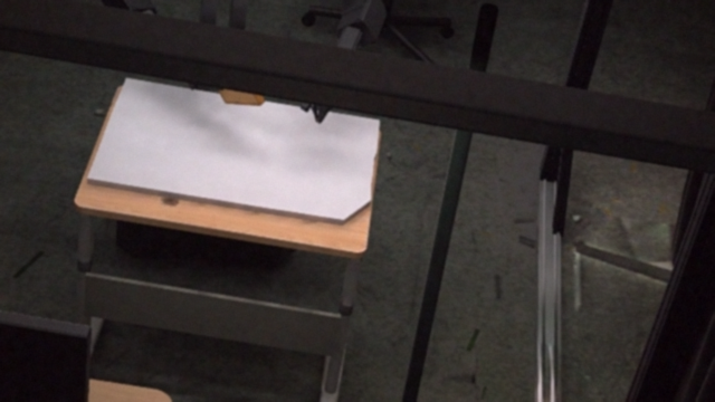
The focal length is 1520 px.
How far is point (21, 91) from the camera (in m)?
5.68
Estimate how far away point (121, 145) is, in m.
4.31
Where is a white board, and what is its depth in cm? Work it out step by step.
Pixel: (230, 164)
Endpoints: (105, 130), (373, 175)
Apparent size = √((373 - 105)² + (175 - 130)²) = 272 px
Physical size ≈ 78.1 cm
Depth = focal length × physical size / apparent size = 1520 × 78.1 / 272 = 436.4 cm
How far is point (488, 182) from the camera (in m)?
5.66
